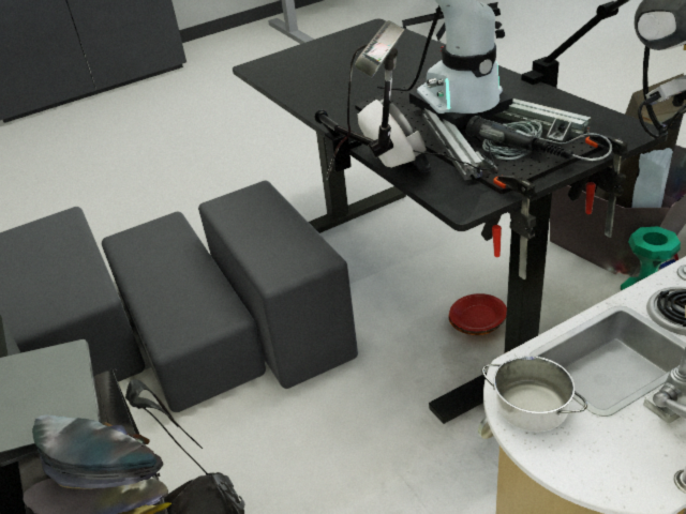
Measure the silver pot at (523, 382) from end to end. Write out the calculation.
True span ≈ 13.5 cm
Endpoints: (513, 357), (555, 427)
Span in the image = √((555 − 513)² + (427 − 357)²) = 82 px
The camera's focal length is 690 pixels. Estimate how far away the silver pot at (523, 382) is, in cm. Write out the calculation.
Distance from the camera = focal length × true span ÷ span in the image = 690 × 13.5 ÷ 82 = 113.6 cm
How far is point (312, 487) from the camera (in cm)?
180.1
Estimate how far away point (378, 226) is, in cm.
269.1
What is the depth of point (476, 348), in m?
2.100
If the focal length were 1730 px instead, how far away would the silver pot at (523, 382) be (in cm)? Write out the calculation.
Distance from the camera = focal length × true span ÷ span in the image = 1730 × 13.5 ÷ 82 = 284.8 cm
